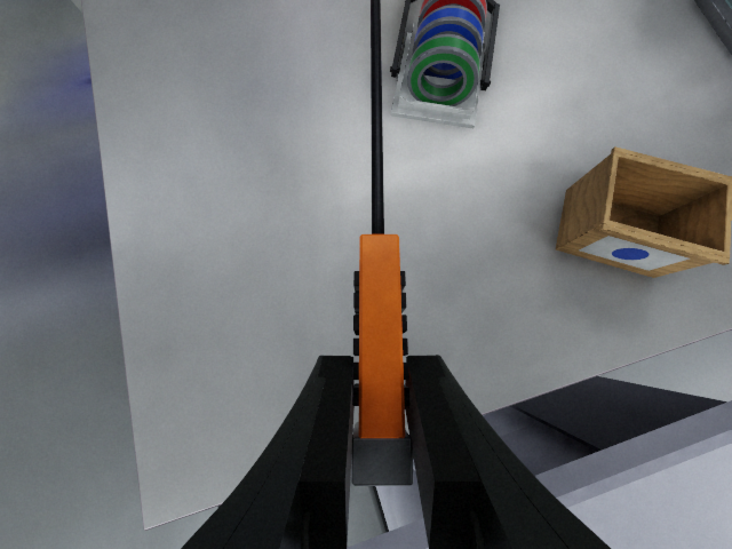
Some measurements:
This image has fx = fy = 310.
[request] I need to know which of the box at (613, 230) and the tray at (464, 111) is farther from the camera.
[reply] The tray
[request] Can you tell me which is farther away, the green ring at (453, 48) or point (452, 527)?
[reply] The green ring at (453, 48)
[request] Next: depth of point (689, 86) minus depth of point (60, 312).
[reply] Roughly -76.7 centimeters
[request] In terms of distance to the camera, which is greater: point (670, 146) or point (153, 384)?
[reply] Point (670, 146)
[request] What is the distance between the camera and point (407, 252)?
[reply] Roughly 20.7 centimeters
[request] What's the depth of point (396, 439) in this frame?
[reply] Roughly 9.2 centimeters
